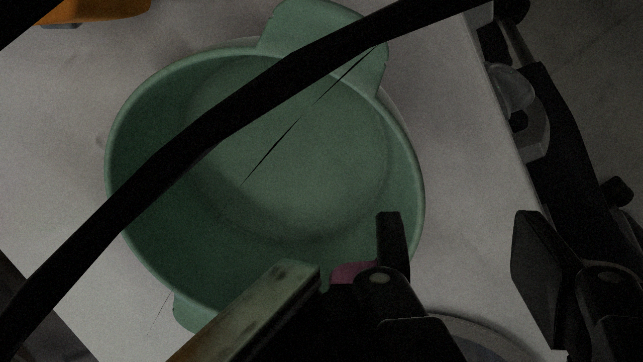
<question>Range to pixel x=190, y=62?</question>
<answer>7.2 in</answer>
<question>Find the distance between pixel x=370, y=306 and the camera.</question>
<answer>4.4 in</answer>
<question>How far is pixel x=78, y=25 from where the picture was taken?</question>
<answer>9.7 in</answer>
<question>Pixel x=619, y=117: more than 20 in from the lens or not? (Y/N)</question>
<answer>Y</answer>
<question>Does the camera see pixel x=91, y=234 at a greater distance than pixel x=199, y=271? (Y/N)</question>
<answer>N</answer>
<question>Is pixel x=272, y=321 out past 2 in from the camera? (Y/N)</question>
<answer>Y</answer>
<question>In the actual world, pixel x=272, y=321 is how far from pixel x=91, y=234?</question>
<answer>1.5 in</answer>
